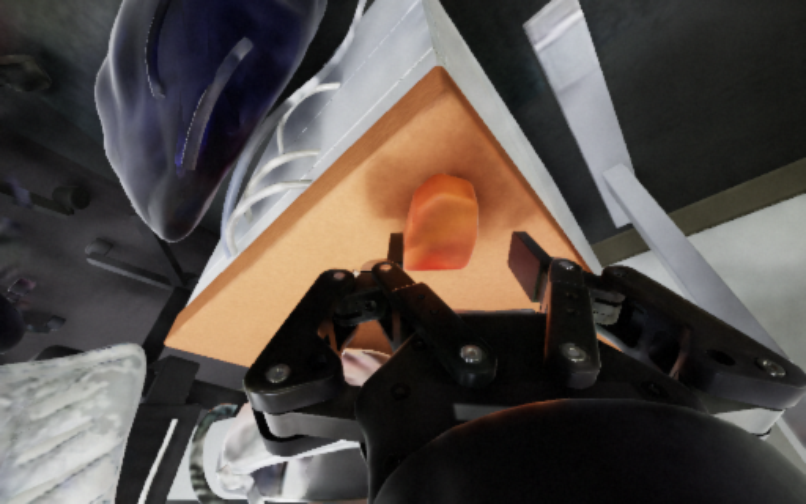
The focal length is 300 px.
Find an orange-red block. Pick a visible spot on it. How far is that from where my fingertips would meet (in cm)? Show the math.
Where the fingertips would meet: pixel (455, 242), depth ~ 17.3 cm
Orange-red block: pixel (441, 208), depth ~ 15.6 cm
Forward = object depth - fingertip depth = 15.6 - 17.3 = -1.7 cm
Right of the fingertips ~ -1.0 cm
Down from the fingertips ~ -1.7 cm
Total distance = sqrt(forward**2 + right**2 + down**2) = sqrt((-1.7)**2 + (-1.0)**2 + (-1.7)**2) = 2.6 cm
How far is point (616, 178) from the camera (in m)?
0.735
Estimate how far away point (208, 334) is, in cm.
30.8
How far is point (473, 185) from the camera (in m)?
0.169
